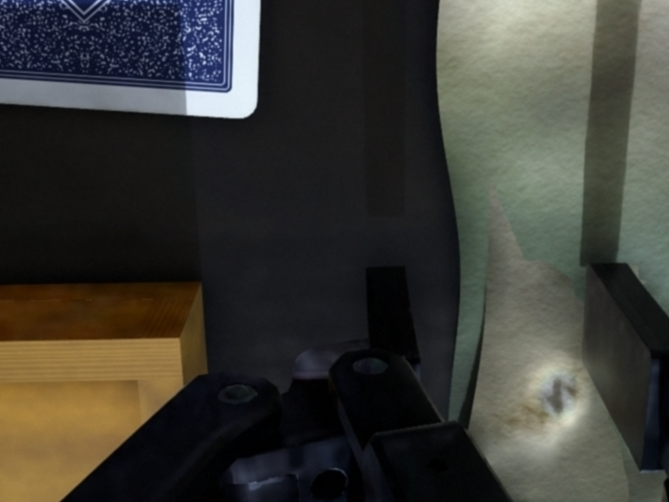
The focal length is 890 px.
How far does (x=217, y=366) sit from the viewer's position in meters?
0.188

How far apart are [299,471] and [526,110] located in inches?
3.20

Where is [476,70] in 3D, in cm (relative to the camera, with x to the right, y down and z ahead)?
(2.6, -3.3, 16.2)

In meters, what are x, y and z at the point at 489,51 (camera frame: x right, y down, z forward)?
(0.028, -0.037, 0.160)

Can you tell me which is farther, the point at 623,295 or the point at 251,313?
the point at 251,313

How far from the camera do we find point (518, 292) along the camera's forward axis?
0.177 metres

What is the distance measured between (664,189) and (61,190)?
0.116 metres

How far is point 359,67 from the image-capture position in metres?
0.165

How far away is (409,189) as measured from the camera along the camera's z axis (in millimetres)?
173

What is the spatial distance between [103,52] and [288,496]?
8.7 cm

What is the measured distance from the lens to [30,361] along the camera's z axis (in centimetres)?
15.9

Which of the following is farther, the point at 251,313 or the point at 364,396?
the point at 251,313

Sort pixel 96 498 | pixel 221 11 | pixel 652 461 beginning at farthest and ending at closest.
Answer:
pixel 221 11
pixel 652 461
pixel 96 498

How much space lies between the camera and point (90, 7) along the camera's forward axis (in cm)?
15.9

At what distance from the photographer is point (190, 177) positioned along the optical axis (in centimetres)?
17.3

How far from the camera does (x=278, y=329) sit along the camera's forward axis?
0.605ft

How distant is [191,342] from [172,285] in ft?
0.050

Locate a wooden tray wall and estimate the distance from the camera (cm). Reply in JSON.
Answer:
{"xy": [32, 336], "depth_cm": 15.9}
